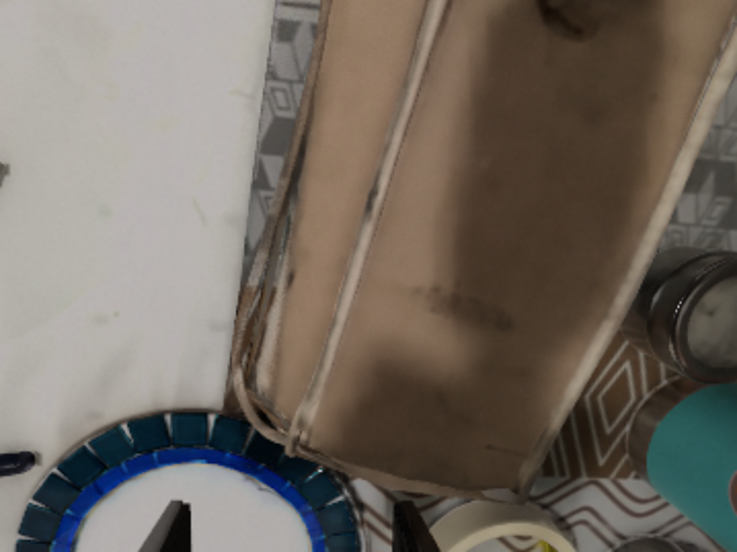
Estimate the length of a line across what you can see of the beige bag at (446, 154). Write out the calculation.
True size ≈ 14.9 cm
Edges: (295, 118), (673, 209)
Apparent size = √((673 − 295)² + (209 − 118)²) = 389 px
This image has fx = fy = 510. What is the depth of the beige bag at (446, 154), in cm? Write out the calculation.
Depth = focal length × true size / apparent size = 510 × 14.9 / 389 = 19.5 cm
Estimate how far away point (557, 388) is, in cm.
21.4
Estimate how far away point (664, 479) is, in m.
0.279
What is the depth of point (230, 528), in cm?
29.6
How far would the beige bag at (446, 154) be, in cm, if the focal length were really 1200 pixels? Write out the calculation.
Depth = focal length × true size / apparent size = 1200 × 14.9 / 389 = 46.0 cm
